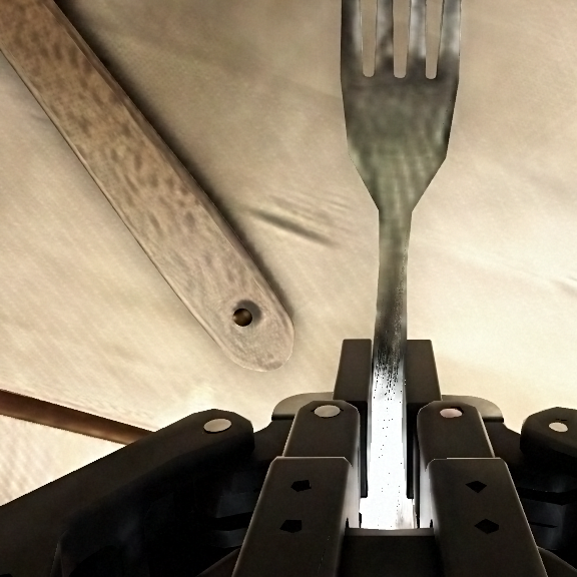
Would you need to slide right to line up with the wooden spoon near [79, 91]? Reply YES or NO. NO
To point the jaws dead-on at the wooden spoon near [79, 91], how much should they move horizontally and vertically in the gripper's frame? It's 0.089 meters to the left and 0.067 meters up in the gripper's frame.
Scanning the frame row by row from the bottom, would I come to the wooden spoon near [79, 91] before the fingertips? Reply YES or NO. NO.
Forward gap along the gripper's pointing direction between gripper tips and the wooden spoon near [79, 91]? About 0.051 meters along the axis.
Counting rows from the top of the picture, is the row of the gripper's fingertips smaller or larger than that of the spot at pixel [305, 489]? The row number is smaller for the gripper's fingertips.
